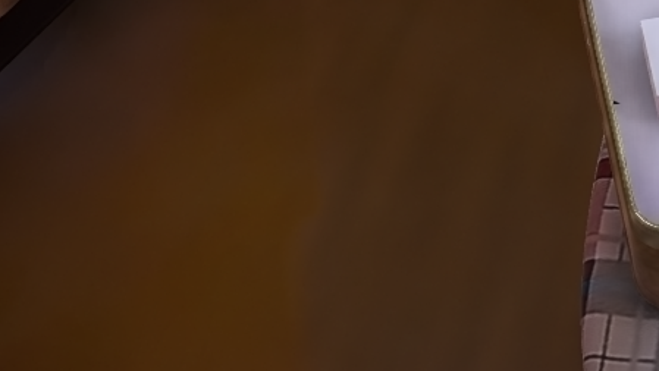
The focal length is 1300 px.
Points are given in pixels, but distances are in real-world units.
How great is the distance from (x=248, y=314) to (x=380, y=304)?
0.410ft

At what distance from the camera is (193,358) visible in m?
1.210

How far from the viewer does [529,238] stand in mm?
1178

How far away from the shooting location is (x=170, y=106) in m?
1.397

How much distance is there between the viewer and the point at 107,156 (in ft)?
4.530

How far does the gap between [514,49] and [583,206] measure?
0.209m

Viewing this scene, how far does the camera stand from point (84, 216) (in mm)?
1343

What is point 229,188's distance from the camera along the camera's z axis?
131.1 centimetres

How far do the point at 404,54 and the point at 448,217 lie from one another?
21.4 cm

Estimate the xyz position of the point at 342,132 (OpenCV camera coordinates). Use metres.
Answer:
(0.014, -0.053, 1.310)

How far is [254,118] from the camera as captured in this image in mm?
1354

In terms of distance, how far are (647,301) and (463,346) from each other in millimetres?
656

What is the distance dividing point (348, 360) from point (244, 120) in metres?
0.312

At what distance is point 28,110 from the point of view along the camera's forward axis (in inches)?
57.14

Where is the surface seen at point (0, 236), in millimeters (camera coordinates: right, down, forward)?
(-327, 50, 1358)

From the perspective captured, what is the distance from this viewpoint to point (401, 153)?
1275 millimetres

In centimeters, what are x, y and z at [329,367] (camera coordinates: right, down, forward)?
(0.1, 15.9, 116.3)
